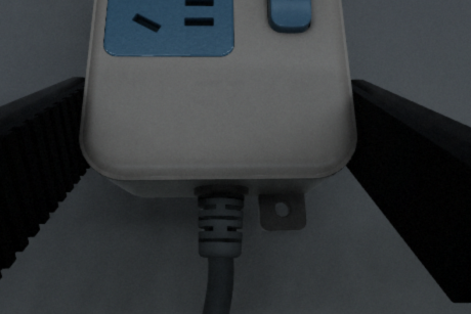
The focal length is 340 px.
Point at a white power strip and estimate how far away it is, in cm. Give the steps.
Pixel: (163, 53)
Endpoints: (81, 115), (355, 115)
Size in pixels = 355 - 81 = 274 px
Real size ≈ 6.8 cm
Distance = focal length * real size / size in pixels = 340 * 6.8 / 274 = 8.4 cm
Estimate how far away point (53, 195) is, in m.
0.072
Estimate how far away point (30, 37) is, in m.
0.184
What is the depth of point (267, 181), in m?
0.085
